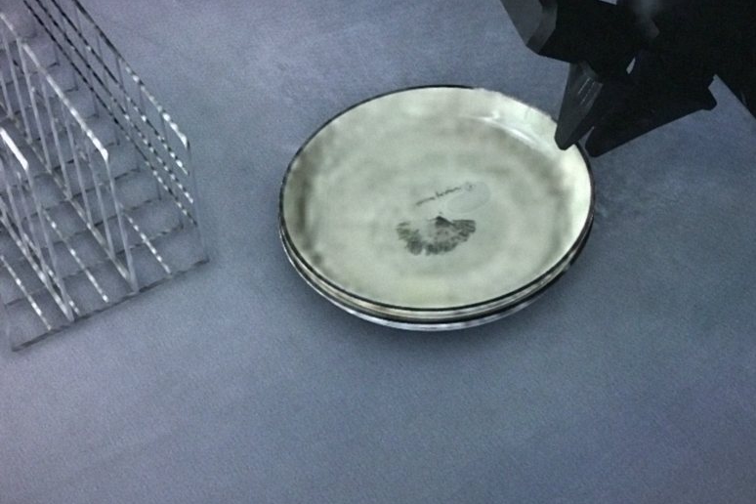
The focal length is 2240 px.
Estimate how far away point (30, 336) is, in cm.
125.9
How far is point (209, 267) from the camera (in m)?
1.291
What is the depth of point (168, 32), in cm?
142.9
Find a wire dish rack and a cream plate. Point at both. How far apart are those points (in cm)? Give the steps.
Wire dish rack: at (48, 284), depth ≈ 127.3 cm
Cream plate: at (441, 230), depth ≈ 128.3 cm
Offset across the image ≈ 22.5 cm
Depth offset = 128.3 − 127.3 = 1.0 cm
Straight-line distance = √(offset across the image² + depth offset²) = √(22.5² + 1.0²) = 22.5 cm
